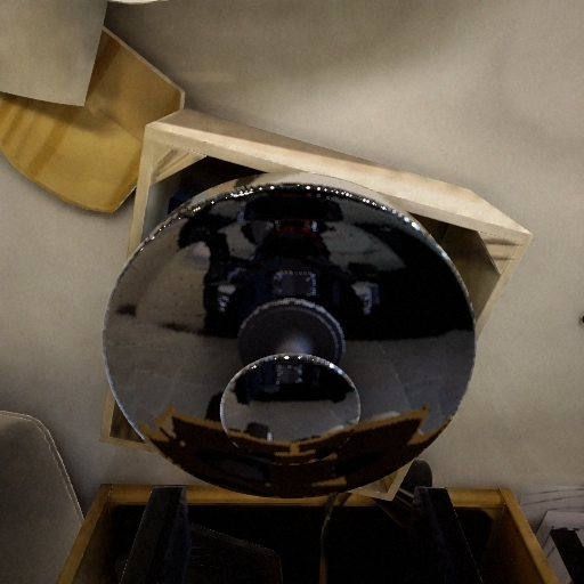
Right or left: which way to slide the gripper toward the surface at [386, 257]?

I'd say right.

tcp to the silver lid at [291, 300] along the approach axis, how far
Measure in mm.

About 46 mm along the axis.

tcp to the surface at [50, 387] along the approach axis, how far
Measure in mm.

It's 128 mm.

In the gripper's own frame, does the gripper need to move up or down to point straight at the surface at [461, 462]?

Move down.

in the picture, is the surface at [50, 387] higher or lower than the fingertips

The surface at [50, 387] is higher in the picture.

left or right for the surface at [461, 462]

Should be right.

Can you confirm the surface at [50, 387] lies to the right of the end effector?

no

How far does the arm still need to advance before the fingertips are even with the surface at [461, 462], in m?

0.128 m in the pointing direction.

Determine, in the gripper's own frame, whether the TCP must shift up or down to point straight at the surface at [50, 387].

Shift down.

